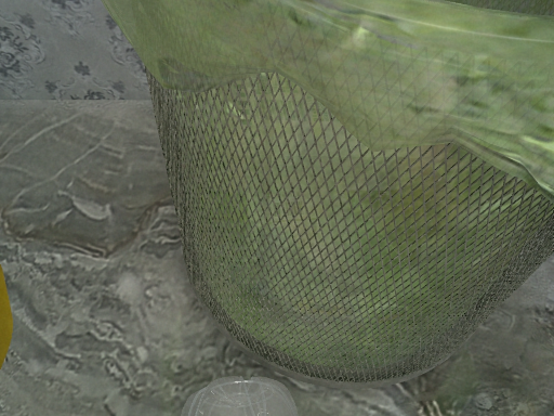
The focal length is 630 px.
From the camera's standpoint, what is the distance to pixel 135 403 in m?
0.36

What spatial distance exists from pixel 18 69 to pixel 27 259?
0.17 meters

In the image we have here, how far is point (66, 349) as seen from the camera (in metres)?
0.38

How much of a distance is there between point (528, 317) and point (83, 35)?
0.38 meters

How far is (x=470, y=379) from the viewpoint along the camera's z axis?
38.8cm

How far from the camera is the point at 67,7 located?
454 millimetres

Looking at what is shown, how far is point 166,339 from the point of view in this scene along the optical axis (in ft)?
1.27

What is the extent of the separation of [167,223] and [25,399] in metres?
0.14

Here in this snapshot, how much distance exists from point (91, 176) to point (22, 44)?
11.8 cm

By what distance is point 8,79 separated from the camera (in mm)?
505

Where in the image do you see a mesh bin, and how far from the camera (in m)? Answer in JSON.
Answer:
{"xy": [226, 327], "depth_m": 0.392}

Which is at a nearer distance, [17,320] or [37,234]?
[17,320]

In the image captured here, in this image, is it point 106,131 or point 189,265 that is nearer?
point 189,265

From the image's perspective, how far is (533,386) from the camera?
38.9 centimetres

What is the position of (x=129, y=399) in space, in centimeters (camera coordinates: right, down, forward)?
(-8.6, 11.1, 36.5)

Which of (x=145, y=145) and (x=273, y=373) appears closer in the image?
(x=273, y=373)

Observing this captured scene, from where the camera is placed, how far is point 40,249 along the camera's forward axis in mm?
419

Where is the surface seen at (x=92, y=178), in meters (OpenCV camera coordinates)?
(-0.134, -0.022, 0.457)
